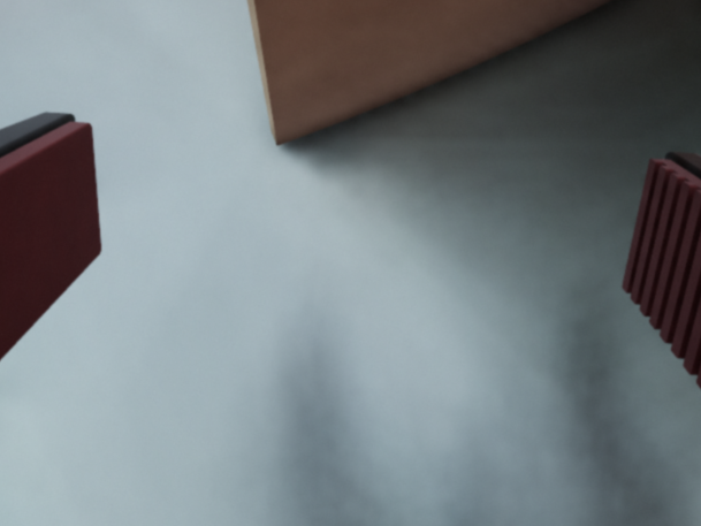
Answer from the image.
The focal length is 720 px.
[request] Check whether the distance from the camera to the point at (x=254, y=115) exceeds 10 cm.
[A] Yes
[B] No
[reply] A
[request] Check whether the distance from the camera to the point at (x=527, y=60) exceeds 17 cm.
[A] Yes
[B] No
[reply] A
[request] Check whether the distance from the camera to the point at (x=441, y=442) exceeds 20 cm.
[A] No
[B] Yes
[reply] B
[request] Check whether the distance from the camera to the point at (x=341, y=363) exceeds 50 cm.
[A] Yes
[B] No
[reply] B
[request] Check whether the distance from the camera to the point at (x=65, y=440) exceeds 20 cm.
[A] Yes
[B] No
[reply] A
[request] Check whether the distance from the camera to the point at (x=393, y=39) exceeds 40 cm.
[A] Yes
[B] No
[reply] B
